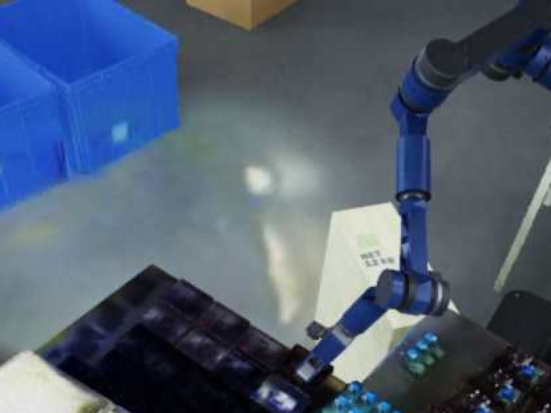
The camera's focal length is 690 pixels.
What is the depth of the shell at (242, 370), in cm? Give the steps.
Actual span ≈ 9.1 cm
Edge pixels: (223, 358), (260, 383)
Span in the image = √((260 − 223)² + (383 − 358)²) = 45 px
Distance = focal length × actual span ÷ span in the image = 690 × 9.1 ÷ 45 = 139.5 cm
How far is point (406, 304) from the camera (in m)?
1.059
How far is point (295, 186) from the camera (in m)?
2.873
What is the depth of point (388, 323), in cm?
170.0
